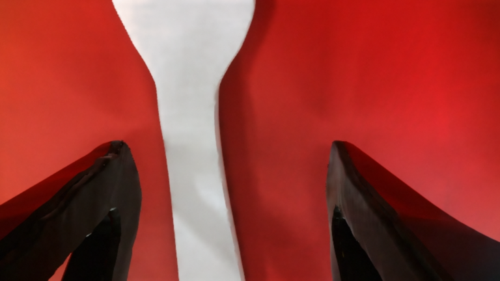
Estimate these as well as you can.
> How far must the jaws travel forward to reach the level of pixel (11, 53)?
1.2 cm
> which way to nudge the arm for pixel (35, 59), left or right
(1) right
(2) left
2
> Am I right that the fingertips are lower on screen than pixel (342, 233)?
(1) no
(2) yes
1
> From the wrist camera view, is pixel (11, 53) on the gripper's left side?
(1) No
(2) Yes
2
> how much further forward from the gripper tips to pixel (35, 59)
1.2 cm
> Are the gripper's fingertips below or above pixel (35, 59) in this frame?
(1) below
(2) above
1
